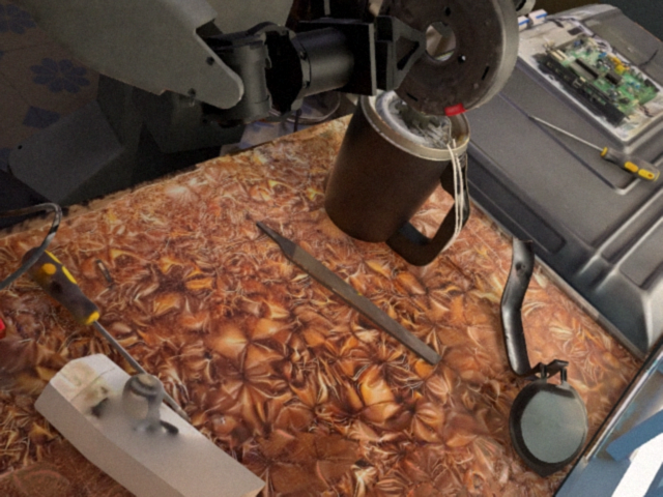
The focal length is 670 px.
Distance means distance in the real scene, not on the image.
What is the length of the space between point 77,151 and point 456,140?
37.30 inches

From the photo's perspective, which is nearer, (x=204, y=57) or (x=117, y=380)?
(x=204, y=57)

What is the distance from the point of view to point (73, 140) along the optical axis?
1478mm

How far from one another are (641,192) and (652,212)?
5.1 centimetres

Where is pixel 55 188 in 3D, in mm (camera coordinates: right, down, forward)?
(-593, -128, 1431)

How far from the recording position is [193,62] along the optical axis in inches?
20.81

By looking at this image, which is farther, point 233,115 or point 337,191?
point 337,191

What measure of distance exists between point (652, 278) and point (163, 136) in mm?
847

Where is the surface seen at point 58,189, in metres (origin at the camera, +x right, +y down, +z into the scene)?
(-0.585, -0.126, 1.428)

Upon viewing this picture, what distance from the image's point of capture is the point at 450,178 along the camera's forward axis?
0.84 metres

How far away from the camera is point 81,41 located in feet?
1.72

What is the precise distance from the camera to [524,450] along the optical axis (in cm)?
77.8

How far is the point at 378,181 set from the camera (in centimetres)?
84.4

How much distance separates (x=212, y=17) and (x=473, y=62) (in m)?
0.25

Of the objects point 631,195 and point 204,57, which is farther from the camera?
point 631,195

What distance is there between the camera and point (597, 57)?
1459 mm

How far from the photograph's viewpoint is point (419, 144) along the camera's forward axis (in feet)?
2.61
